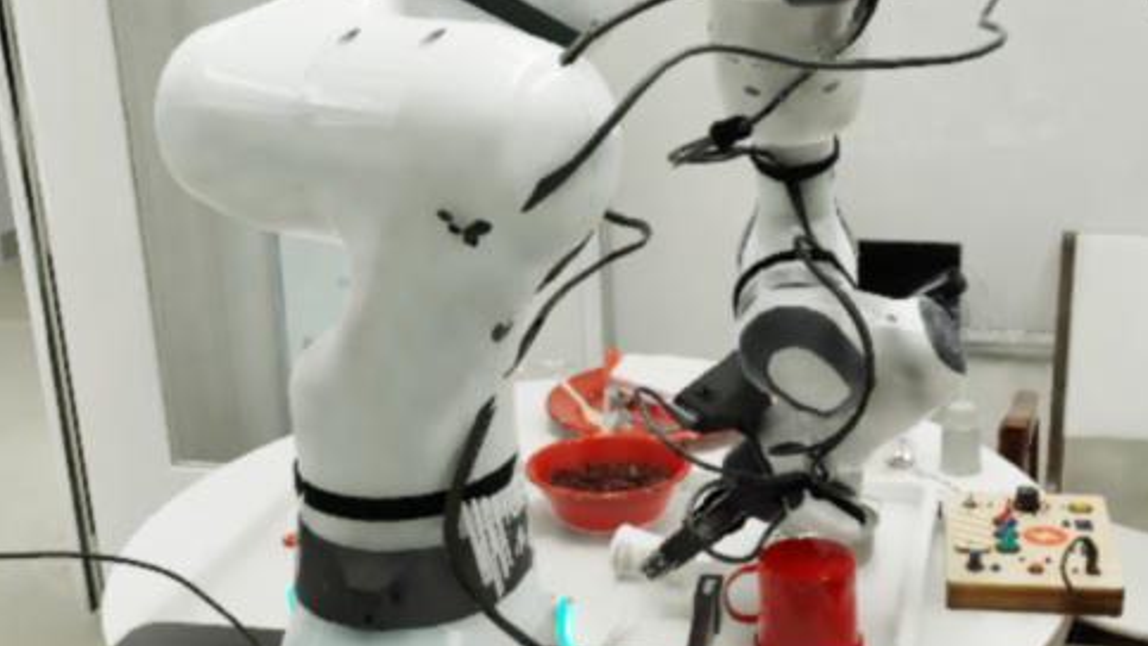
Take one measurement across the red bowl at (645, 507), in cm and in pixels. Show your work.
True size: about 13.8 cm
Edge pixels: (532, 483), (679, 483)
Apparent size = 679 - 532 = 147 px
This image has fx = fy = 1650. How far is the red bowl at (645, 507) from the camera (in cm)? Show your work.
Depth = focal length * true size / apparent size = 1650 * 13.8 / 147 = 154.9 cm
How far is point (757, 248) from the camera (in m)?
1.327
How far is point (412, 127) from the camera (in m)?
0.702
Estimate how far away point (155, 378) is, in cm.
282.0
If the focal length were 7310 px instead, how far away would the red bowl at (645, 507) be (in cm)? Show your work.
Depth = focal length * true size / apparent size = 7310 * 13.8 / 147 = 686.2 cm
